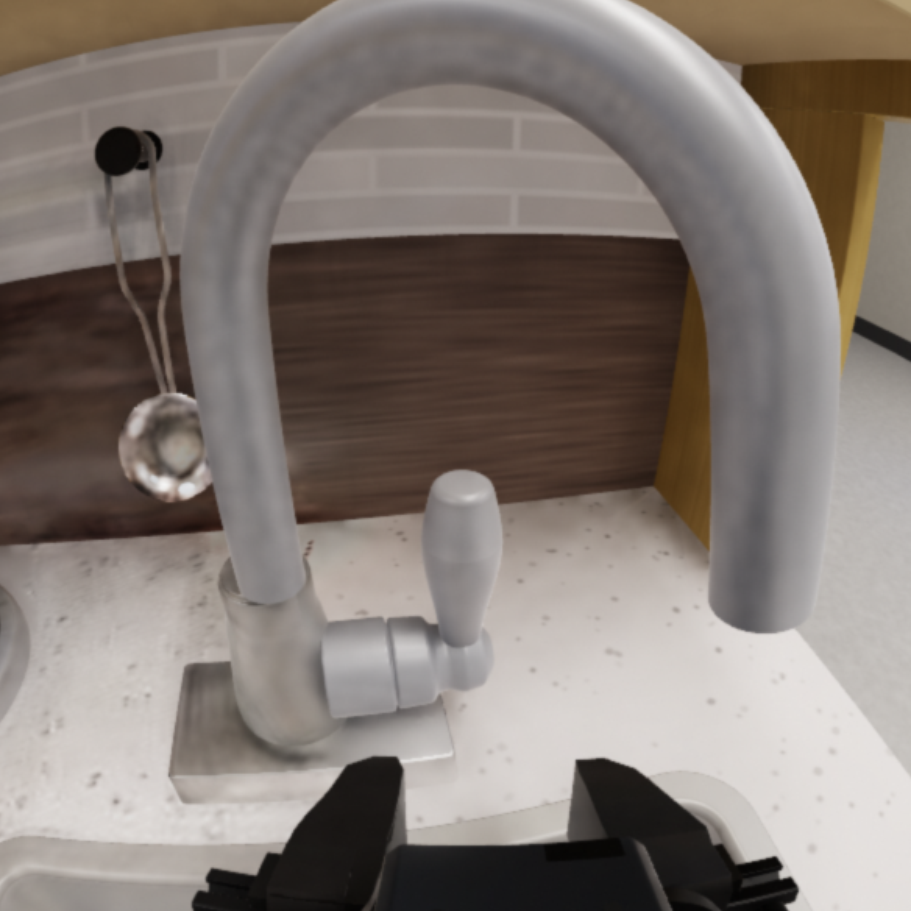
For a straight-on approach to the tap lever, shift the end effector 0.010 m left and 0.048 m up.
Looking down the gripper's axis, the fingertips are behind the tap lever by 0.033 m.
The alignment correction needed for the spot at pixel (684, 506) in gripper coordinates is 0.112 m right and 0.040 m up.
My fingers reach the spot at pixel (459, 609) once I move 0.007 m left, 0.032 m up and 0.042 m forward.
